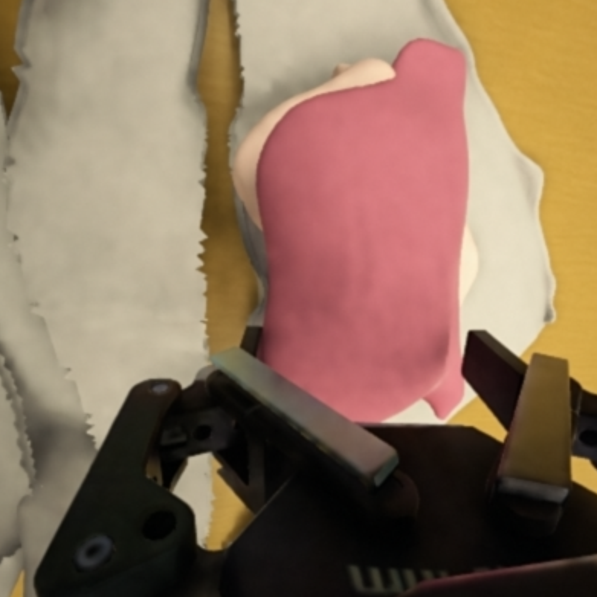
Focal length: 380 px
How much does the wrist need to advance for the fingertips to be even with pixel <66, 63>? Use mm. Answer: I'd say 5 millimeters.
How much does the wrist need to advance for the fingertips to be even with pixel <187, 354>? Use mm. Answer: I'd say 16 millimeters.
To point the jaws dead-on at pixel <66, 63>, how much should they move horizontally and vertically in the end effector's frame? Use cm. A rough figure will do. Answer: Move 11 centimeters to the left and 11 centimeters up.
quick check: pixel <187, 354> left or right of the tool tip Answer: Easy: left.
